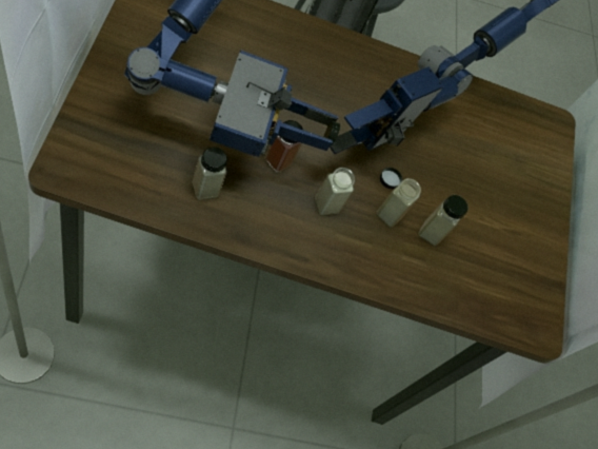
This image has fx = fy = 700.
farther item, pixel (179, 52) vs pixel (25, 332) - Pixel (25, 332).
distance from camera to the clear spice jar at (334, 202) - 120 centimetres.
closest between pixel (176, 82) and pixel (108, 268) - Pixel (176, 82).
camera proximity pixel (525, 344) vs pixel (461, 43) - Pixel (525, 344).
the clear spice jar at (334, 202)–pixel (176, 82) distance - 33 centimetres.
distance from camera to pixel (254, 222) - 119 centimetres.
